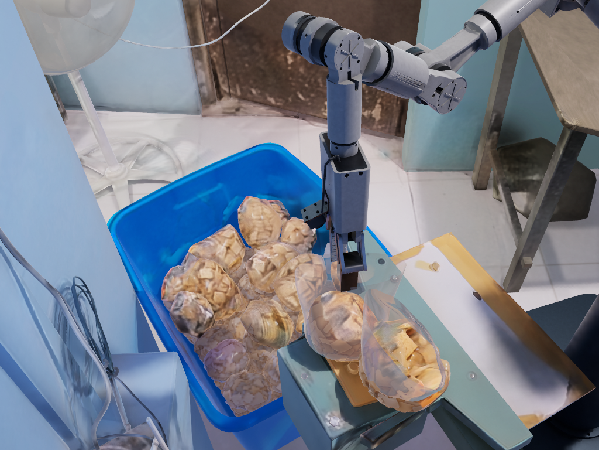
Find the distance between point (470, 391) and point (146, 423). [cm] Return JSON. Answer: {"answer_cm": 58}
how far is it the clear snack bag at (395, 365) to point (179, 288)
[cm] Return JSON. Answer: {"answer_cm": 99}
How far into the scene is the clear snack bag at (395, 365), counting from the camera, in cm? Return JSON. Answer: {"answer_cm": 80}
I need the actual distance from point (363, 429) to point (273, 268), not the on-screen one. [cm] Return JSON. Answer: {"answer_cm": 76}
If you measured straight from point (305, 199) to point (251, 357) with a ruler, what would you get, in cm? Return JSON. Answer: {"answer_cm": 47}
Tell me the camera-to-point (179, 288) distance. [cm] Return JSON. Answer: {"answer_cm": 169}
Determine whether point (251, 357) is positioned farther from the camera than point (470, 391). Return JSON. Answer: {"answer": true}
